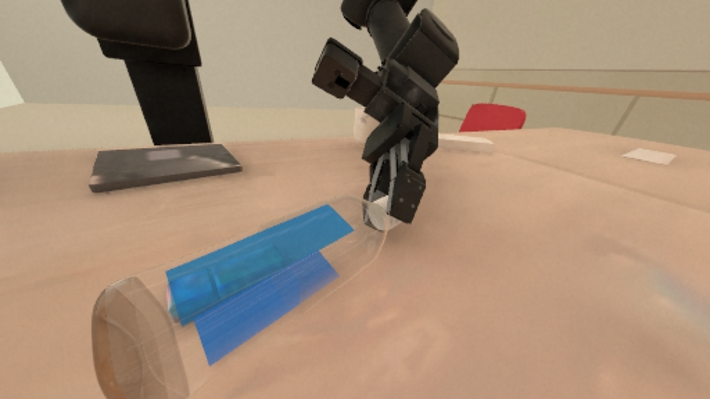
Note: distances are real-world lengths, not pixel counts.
Distance (the point at (x=182, y=50), the point at (x=479, y=110)) - 1656 millimetres
the clear bottle at (x=165, y=342) depth from viewpoint - 91 millimetres
nearer to lens (the point at (x=479, y=110) / the point at (x=179, y=168)) - the point at (x=179, y=168)
direct distance the point at (x=165, y=158)–the dark grey notebook at (x=104, y=176) - 89 millimetres
the dark grey notebook at (x=104, y=176) depth - 306 millimetres
lens-to-point at (x=168, y=121) distance - 637 millimetres
the point at (x=182, y=50) z distance from camera - 552 millimetres
the point at (x=165, y=158) range from camera - 383 millimetres
